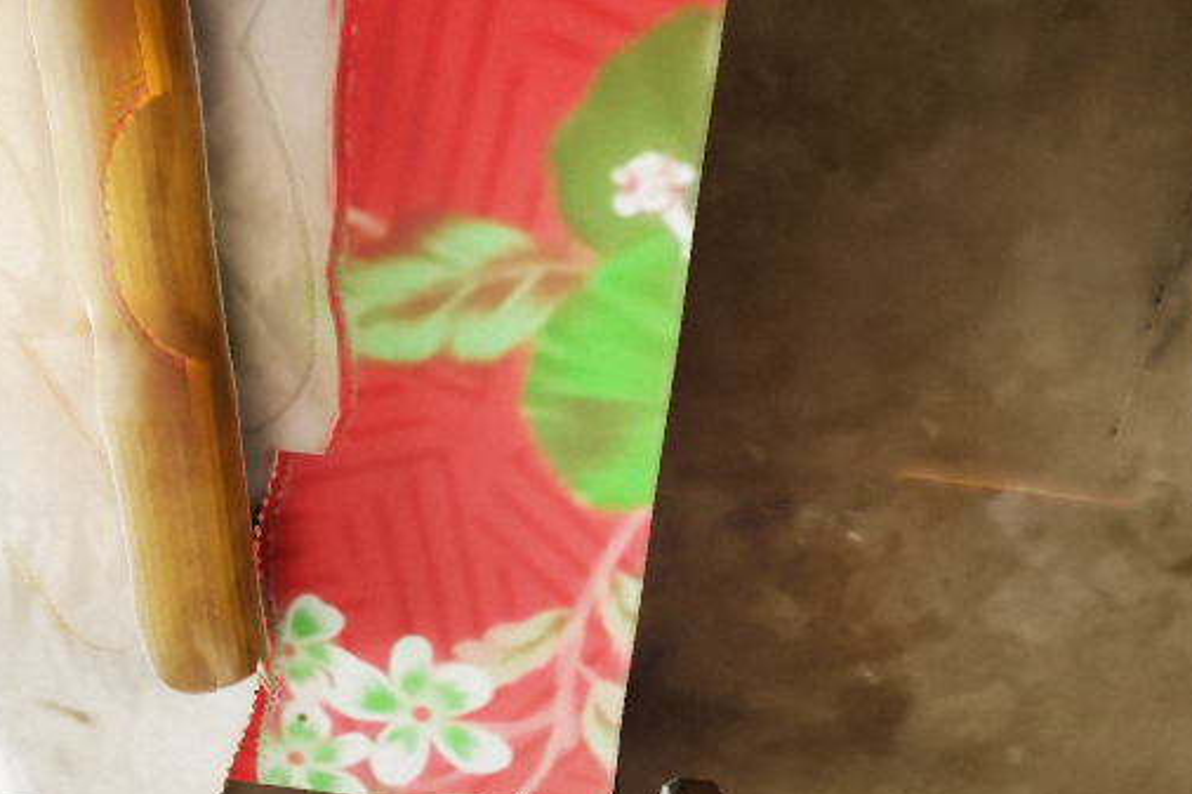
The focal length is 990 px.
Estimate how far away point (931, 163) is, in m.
0.489
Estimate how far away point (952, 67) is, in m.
0.472
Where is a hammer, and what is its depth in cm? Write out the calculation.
Pixel: (151, 312)
Edges: (92, 324), (223, 306)
Size in the image = sqrt((223 - 92)^2 + (324 - 306)^2) = 132 px
Actual size: about 2.3 cm
Distance from the camera = focal length * actual size / size in the image = 990 * 2.3 / 132 = 17.2 cm
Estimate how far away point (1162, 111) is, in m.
0.477
